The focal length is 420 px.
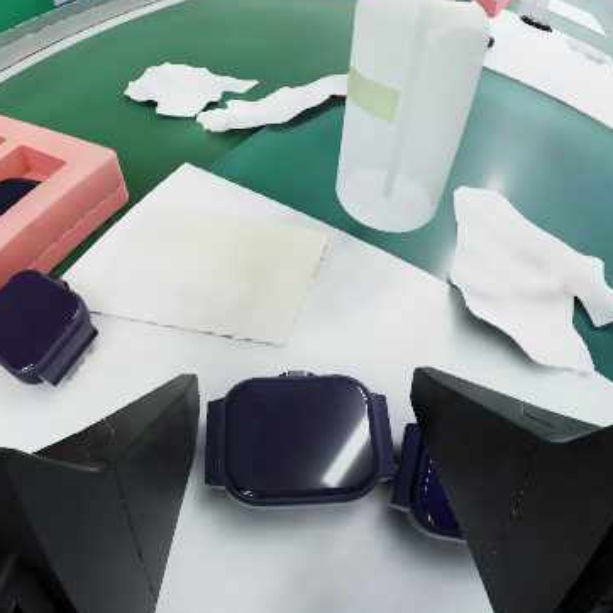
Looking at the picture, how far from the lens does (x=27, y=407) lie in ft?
0.44

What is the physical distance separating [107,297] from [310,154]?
0.481ft

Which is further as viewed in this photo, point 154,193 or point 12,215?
point 154,193

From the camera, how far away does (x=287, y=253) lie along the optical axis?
0.18 metres

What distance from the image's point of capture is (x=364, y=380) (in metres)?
0.15

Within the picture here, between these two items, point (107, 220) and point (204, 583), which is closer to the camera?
point (204, 583)

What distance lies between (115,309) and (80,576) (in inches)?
5.42

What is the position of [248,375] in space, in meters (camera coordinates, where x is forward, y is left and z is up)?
(0.152, 0.022, -0.025)

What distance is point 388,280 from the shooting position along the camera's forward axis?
0.18m

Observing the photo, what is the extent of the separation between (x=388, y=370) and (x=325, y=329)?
0.097 feet

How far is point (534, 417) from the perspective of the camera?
0.07 meters

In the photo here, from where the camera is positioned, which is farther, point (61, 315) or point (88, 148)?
point (88, 148)

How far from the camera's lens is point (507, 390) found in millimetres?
152

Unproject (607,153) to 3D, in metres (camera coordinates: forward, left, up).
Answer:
(0.296, -0.280, 0.139)

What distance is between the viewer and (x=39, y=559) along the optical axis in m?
0.03

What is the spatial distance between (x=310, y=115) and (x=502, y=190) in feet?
0.45

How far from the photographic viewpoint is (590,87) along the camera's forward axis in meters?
0.39

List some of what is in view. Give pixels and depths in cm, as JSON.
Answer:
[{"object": "white wipe", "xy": [505, 288], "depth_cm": 18.4}, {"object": "translucent bottle", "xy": [434, 4], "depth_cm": 11.4}, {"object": "dark watch", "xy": [298, 466], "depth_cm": 11.9}]
